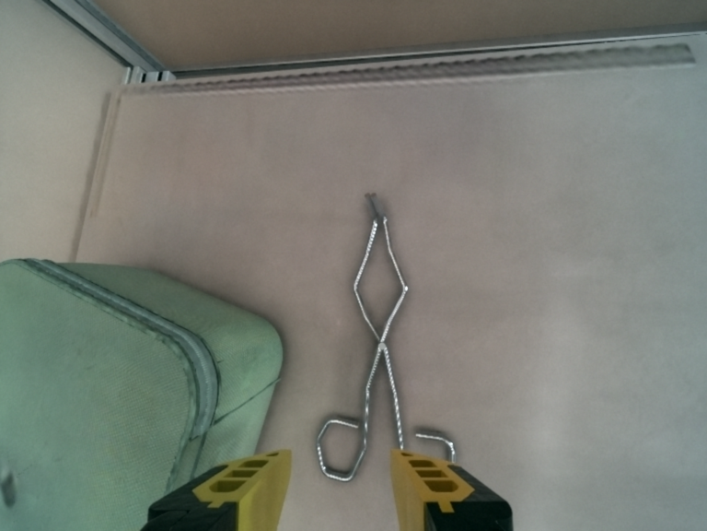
(1) Any idea how far the surface at <303, 305> is from the surface at <206, 97>?
Solution: 263 mm
(2) Hey, which is nearer the camera, the surface at <217, 45> or the surface at <389, 361>?
Solution: the surface at <389, 361>
(3) Range to the surface at <573, 280>?
Solution: 163 mm
